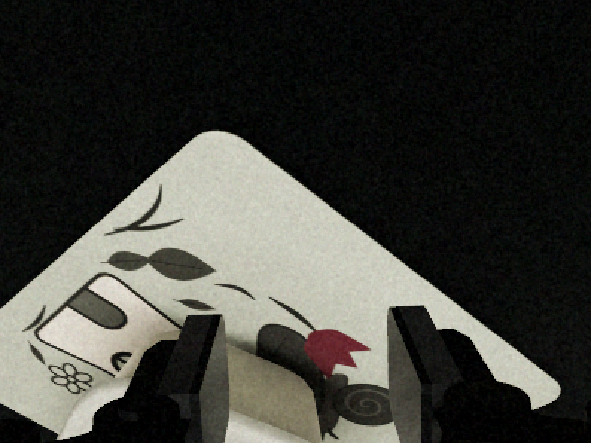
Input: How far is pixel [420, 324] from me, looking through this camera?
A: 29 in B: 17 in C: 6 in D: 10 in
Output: C
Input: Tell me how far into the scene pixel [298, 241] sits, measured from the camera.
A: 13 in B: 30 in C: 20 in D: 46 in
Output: A
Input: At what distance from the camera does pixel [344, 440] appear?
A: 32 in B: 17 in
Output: B
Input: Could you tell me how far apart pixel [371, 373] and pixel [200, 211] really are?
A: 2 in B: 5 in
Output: B
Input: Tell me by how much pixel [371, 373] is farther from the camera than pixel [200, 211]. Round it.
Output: 2 in
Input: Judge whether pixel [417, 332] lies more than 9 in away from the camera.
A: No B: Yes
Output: A
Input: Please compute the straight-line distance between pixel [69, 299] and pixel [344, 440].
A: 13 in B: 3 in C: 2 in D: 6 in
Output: D
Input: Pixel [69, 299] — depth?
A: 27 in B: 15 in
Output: B
